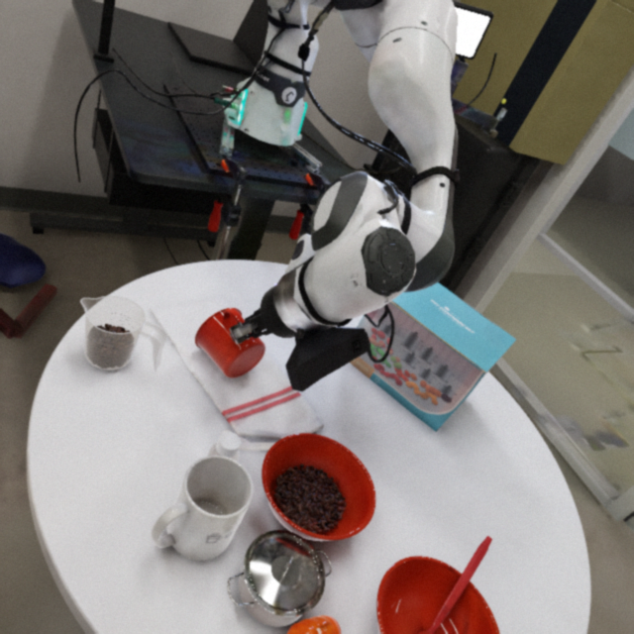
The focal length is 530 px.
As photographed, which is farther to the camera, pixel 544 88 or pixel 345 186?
pixel 544 88

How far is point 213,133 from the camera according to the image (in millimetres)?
1235

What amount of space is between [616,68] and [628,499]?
1610 mm

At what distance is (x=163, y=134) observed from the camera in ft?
3.816

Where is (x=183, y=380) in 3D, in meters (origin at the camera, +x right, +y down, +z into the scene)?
(-0.209, 0.100, 0.834)

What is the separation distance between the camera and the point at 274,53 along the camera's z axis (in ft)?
3.607

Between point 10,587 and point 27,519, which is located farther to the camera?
point 27,519

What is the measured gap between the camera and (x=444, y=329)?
91.2 cm

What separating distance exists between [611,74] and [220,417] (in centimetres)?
198.2

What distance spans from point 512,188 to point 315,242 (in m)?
1.837

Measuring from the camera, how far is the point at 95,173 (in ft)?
7.310

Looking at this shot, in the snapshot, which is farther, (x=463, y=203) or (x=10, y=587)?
(x=463, y=203)

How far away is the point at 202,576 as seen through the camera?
618 mm

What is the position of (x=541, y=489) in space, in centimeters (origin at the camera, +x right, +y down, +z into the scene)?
(39.9, 30.7, 94.5)

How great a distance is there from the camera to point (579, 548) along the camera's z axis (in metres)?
0.870

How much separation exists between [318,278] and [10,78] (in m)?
1.860

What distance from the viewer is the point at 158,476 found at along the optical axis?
0.693 meters

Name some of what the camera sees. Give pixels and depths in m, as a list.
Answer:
- clear plastic container (110, 346): 0.754 m
- red bowl (307, 445): 0.770 m
- red spoon (440, 616): 0.649 m
- small metal cookware (285, 583): 0.602 m
